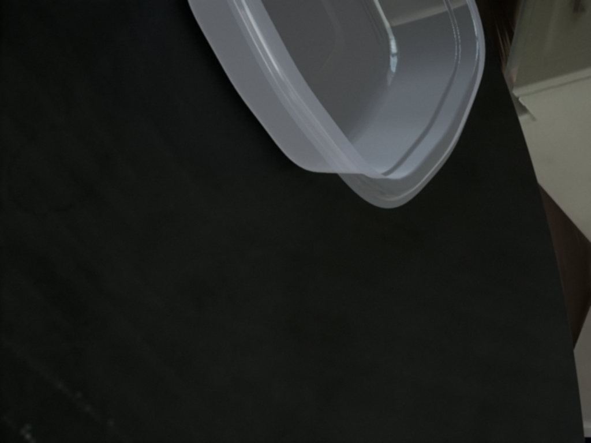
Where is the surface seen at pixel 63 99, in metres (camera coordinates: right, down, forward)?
(-0.096, -0.051, 0.360)

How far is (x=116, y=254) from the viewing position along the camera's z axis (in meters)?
0.367

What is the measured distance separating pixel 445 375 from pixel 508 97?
0.214 metres

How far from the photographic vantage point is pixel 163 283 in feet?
1.253

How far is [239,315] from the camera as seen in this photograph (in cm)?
41.0

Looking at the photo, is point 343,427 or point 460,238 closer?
point 343,427

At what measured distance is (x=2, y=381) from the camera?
12.75 inches

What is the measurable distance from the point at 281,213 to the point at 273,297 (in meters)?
0.044

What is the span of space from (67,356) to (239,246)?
10.5 cm

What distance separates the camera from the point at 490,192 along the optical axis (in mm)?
580

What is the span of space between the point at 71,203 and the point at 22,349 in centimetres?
6.2

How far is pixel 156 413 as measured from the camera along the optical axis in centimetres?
36.9

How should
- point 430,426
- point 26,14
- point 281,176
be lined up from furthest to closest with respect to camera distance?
1. point 430,426
2. point 281,176
3. point 26,14

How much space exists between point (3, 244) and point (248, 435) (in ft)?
0.479

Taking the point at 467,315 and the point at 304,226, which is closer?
the point at 304,226

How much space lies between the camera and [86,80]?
0.369 meters

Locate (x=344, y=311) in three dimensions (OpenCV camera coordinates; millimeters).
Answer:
(26, 48, 462)

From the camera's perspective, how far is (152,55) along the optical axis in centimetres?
39.6

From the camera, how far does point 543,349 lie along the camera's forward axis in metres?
0.598

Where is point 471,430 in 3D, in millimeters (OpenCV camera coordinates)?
(106, 127, 526)

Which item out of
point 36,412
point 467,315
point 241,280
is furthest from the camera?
point 467,315

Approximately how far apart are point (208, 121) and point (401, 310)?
163 mm

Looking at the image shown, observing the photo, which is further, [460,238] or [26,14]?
[460,238]
